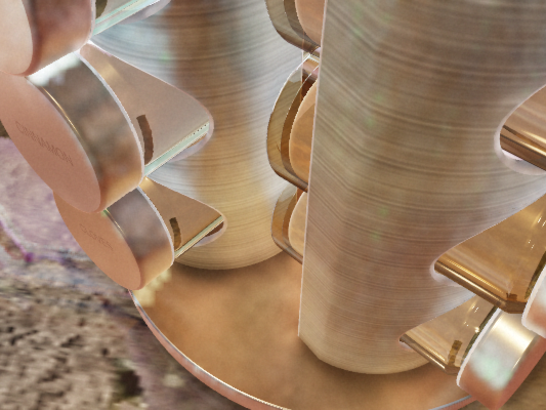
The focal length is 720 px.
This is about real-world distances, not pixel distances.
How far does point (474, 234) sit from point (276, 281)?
0.12 meters

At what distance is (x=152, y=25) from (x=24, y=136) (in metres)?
0.05

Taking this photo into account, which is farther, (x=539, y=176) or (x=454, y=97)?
(x=539, y=176)

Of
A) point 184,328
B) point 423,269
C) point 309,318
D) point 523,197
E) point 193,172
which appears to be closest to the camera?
point 523,197

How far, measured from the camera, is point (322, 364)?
25.5cm

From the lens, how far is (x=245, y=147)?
0.20 m

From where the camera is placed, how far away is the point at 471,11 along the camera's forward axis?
96 millimetres

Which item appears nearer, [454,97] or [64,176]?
[454,97]

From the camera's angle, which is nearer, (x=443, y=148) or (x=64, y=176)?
(x=443, y=148)

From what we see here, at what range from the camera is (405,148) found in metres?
0.13

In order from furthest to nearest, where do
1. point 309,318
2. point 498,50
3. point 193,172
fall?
point 309,318 > point 193,172 > point 498,50

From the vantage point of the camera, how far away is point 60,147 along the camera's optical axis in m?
0.17

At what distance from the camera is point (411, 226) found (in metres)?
0.15

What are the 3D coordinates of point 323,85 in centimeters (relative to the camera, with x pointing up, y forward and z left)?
(2.2, 13.0, -0.9)

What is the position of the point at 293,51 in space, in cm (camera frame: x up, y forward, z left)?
(3.8, 17.9, -0.5)

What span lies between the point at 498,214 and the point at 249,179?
8.9 cm

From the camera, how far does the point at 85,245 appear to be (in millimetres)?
244

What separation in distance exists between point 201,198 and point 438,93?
12.3 centimetres

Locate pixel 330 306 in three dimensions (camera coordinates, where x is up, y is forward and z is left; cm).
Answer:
(-3.0, 20.9, -1.7)

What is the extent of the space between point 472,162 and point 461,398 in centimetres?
14.6

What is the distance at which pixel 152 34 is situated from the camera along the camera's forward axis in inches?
6.29

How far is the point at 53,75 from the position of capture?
16.4 centimetres

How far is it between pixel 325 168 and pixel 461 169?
3.1 centimetres
